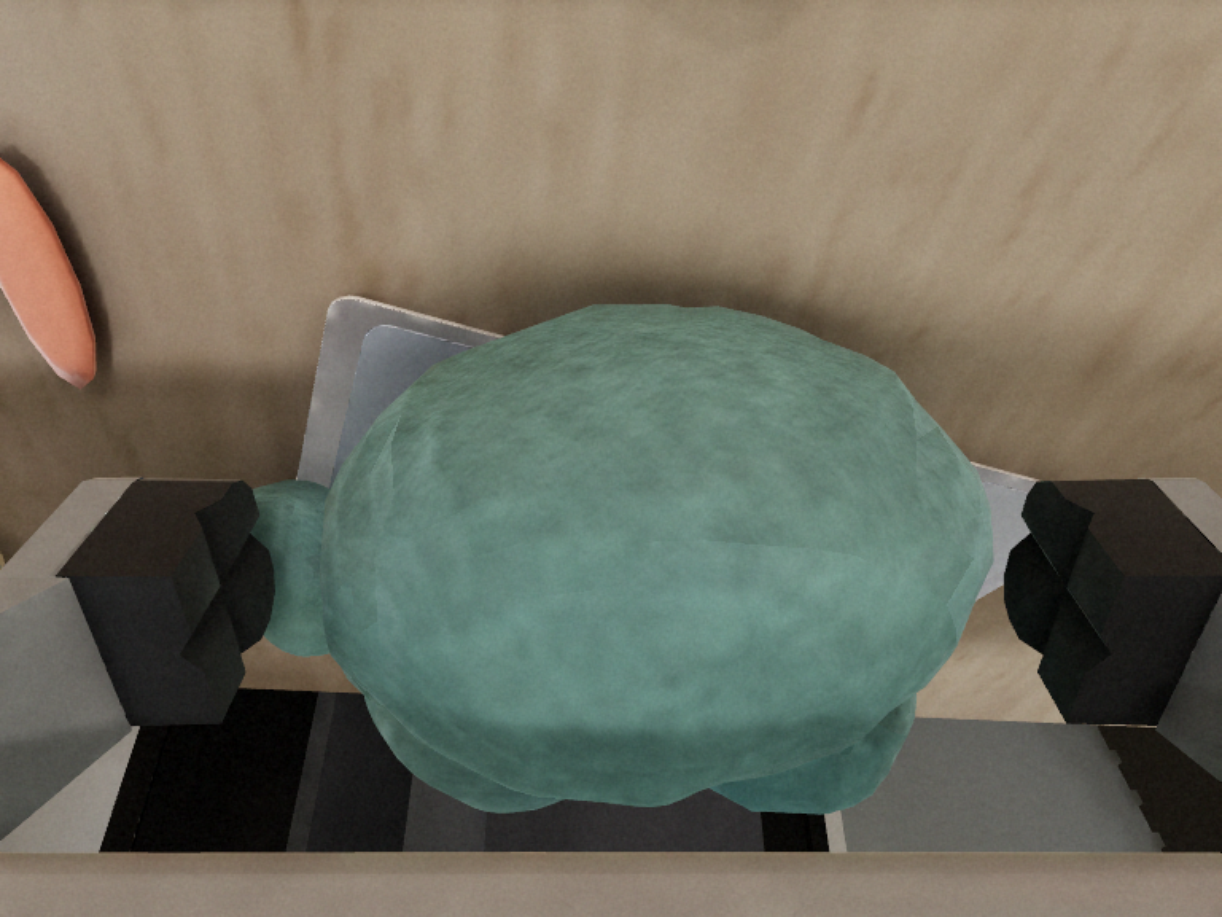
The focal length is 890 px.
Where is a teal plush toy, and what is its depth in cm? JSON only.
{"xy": [712, 551], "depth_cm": 6.9}
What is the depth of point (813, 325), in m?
0.10
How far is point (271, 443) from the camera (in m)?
0.12
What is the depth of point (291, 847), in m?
0.88
